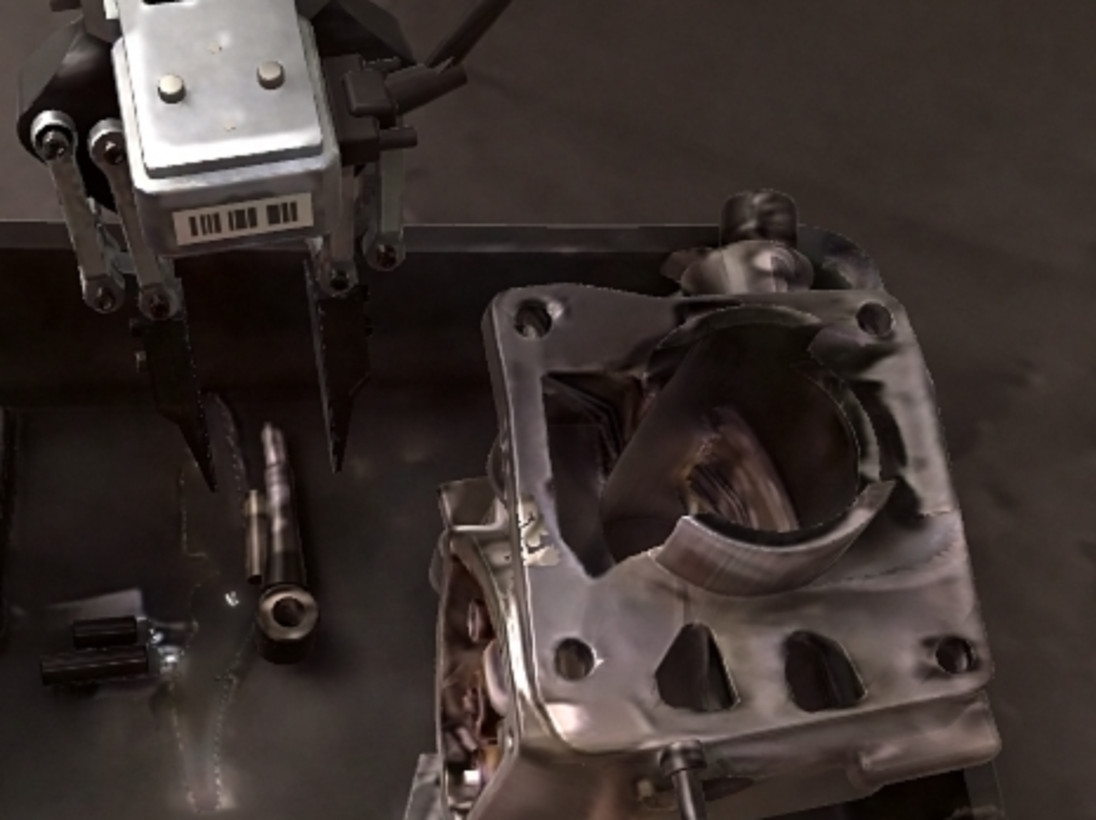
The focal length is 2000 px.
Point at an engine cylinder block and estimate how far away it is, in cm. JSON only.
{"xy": [760, 463], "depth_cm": 53.3}
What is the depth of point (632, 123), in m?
0.70
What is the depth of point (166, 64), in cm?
40.4
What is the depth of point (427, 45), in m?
0.70
